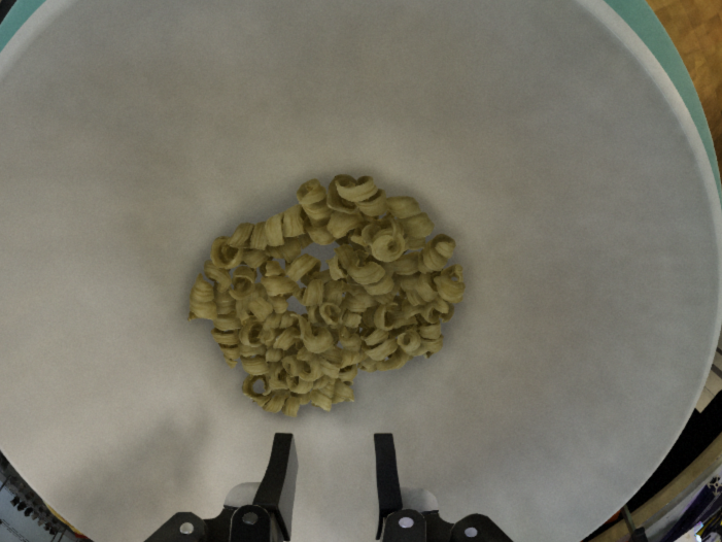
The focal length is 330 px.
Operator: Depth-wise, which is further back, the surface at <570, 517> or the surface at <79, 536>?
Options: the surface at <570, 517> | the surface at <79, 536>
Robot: the surface at <79, 536>
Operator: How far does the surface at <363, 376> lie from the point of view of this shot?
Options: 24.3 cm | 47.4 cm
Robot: 24.3 cm
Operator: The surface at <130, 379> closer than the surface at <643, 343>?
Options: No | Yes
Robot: No
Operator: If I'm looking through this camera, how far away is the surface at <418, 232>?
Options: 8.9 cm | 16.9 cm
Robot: 16.9 cm
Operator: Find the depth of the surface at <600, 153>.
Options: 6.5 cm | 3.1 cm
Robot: 6.5 cm
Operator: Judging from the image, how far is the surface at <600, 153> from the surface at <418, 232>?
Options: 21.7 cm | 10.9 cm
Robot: 10.9 cm
